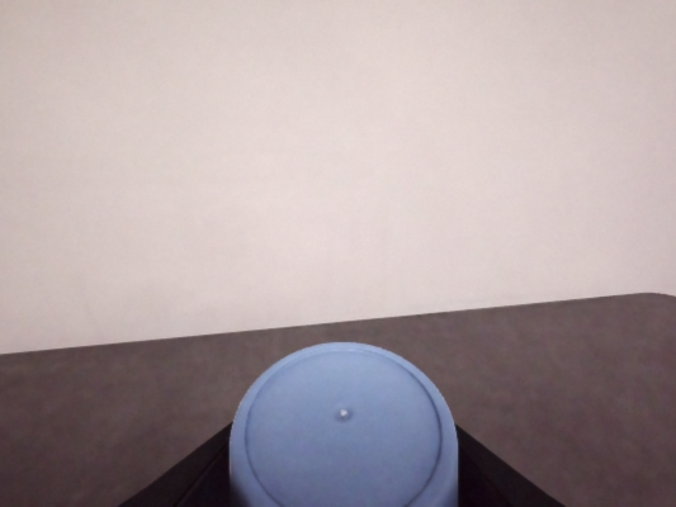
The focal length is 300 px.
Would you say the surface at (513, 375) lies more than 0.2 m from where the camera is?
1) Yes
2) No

1

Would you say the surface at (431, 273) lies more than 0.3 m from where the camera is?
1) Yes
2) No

1

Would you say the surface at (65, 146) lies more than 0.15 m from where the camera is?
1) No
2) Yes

2

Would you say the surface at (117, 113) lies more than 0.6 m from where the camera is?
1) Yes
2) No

2

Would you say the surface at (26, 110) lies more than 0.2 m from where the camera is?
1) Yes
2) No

1

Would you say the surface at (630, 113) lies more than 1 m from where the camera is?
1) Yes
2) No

2

